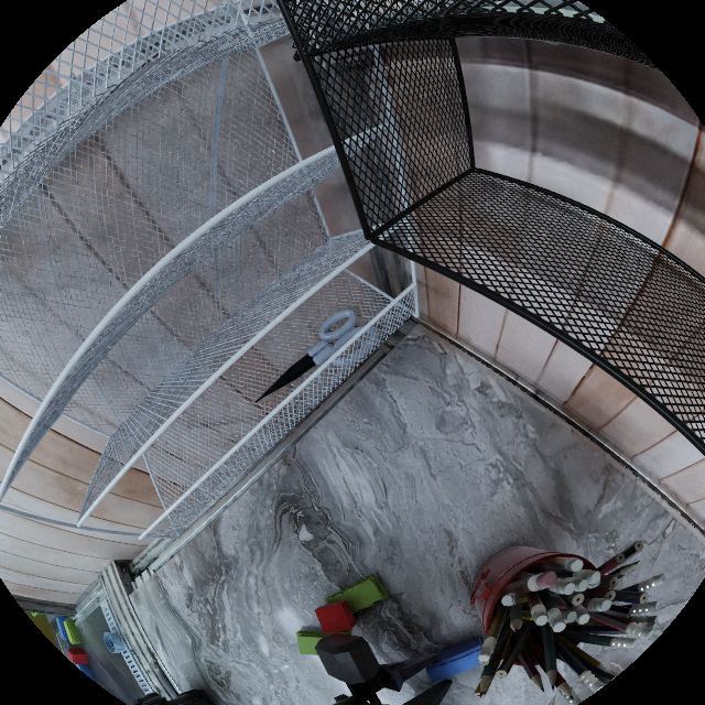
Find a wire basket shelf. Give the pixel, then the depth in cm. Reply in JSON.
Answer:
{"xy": [68, 370], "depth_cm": 7.8}

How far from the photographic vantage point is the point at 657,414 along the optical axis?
0.178 m

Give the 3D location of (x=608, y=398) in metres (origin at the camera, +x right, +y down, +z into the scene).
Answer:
(0.292, 0.052, 0.234)

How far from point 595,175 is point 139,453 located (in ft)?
1.116

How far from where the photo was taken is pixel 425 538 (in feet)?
0.862

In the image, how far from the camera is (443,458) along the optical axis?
0.308 metres

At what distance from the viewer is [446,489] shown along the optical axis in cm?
28.7

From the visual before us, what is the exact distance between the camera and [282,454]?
15.47 inches

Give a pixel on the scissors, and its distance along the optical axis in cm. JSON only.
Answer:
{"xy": [325, 351], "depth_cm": 25.7}

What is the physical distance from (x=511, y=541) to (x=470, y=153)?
14.20 inches

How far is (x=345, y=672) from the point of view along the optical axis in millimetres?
122

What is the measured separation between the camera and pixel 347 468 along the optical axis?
0.332 meters

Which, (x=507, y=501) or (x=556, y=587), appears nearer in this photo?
(x=556, y=587)

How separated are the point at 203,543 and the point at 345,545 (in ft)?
0.714

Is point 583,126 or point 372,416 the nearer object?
point 583,126

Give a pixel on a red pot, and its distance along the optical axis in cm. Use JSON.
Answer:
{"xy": [500, 573], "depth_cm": 16.3}

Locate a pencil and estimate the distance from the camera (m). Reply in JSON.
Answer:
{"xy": [530, 622], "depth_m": 0.115}

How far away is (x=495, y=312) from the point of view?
1.029 feet

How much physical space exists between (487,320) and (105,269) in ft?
1.354

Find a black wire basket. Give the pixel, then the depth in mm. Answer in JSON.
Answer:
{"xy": [302, 43], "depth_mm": 61}

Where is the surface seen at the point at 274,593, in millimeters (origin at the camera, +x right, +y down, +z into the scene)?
(-96, 297, 260)

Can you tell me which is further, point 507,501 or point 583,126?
point 507,501

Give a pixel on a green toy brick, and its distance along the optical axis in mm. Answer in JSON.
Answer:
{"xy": [362, 598], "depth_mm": 228}
